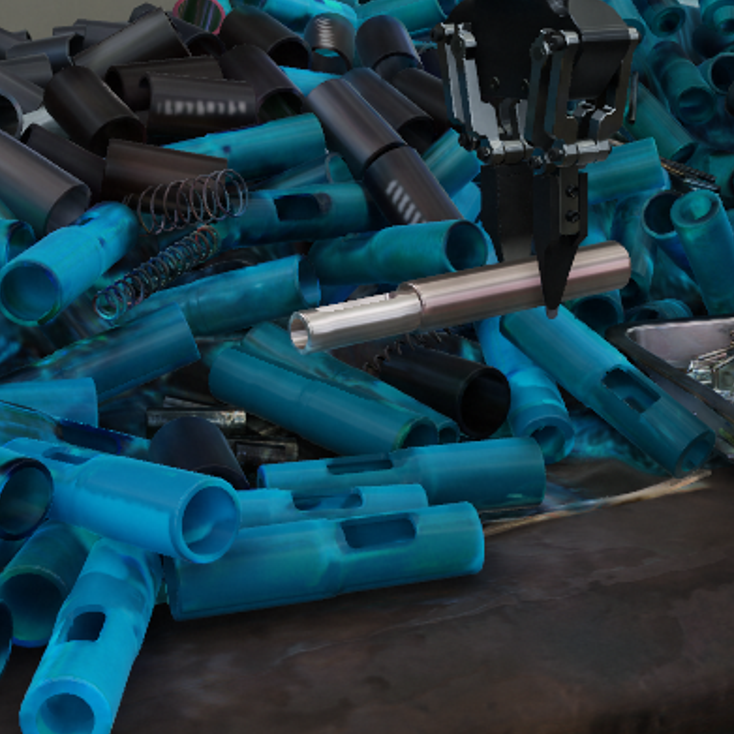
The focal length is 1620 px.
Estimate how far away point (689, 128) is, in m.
1.21
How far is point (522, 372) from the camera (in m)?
0.77
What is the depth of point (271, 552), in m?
0.58
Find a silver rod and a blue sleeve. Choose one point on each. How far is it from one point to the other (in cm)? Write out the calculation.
Silver rod: pixel (395, 308), depth ~ 62.7 cm
Blue sleeve: pixel (378, 556), depth ~ 59.8 cm
Offset across the image ~ 9.0 cm
Depth offset = 62.7 - 59.8 = 2.9 cm
Distance = sqrt(offset across the image**2 + depth offset**2) = sqrt(9.0**2 + 2.9**2) = 9.5 cm
